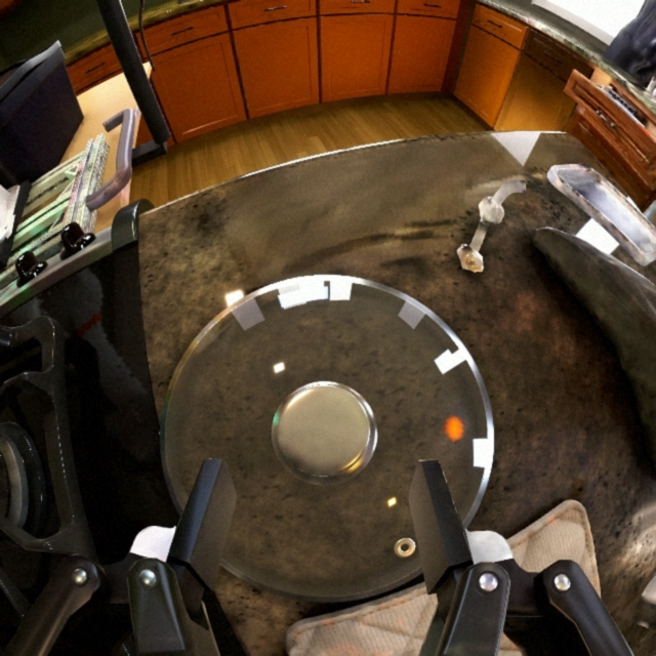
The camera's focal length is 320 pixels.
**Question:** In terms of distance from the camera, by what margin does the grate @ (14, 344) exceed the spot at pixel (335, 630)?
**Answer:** 42 millimeters

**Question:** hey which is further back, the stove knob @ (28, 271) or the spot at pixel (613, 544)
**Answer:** The stove knob @ (28, 271)

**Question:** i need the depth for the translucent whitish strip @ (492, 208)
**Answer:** 205 millimeters

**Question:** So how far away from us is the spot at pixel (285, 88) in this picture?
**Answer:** 1450 millimeters

